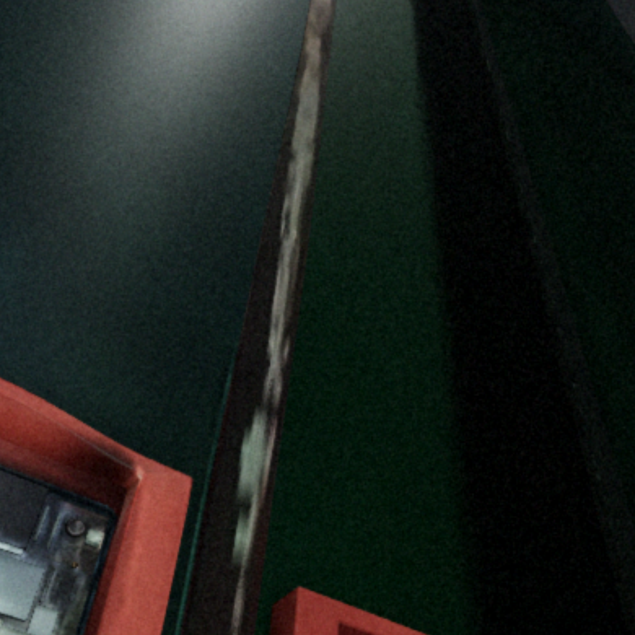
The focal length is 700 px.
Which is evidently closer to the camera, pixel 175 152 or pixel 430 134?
pixel 175 152

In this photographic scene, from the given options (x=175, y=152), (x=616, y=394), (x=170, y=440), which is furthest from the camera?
(x=616, y=394)

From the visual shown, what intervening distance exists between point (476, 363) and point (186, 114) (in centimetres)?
35.9

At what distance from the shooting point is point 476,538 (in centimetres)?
52.3

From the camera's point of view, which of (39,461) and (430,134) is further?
(430,134)

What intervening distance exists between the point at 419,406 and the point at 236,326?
0.177 m

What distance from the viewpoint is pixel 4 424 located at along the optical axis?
338 millimetres

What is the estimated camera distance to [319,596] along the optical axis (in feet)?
1.208

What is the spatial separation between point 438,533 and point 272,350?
0.181 m

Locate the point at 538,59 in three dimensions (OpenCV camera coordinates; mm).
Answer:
(508, -585, 1736)

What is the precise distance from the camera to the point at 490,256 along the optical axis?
87.6 centimetres

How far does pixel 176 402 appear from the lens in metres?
0.435

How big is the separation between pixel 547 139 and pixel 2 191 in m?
1.104

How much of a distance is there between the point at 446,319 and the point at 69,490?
0.459m

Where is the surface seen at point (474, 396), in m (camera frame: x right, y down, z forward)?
(0.145, 0.075, 0.651)

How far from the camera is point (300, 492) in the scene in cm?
45.1

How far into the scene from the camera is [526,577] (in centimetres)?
52.7

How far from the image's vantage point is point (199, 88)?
712 mm

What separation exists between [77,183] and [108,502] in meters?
0.263

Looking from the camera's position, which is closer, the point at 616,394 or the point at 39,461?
the point at 39,461

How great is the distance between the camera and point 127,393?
41.8cm

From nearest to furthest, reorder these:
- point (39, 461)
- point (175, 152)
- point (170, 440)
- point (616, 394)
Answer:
point (39, 461), point (170, 440), point (175, 152), point (616, 394)

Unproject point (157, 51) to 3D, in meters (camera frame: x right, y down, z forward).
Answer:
(-0.156, -0.253, 0.711)
